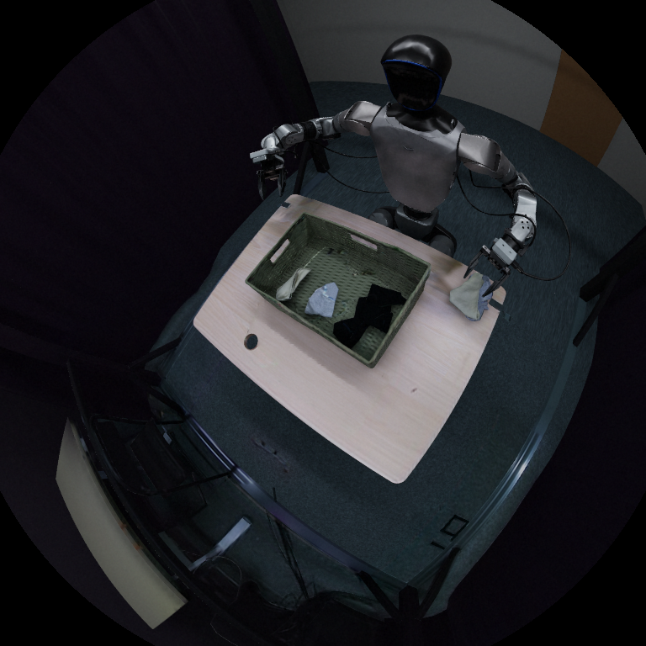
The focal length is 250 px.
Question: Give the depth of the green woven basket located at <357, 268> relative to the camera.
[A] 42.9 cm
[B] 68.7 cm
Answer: B

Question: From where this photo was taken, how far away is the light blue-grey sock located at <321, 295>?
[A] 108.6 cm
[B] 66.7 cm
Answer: B

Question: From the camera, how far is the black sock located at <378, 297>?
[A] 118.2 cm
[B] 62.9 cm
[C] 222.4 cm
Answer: B

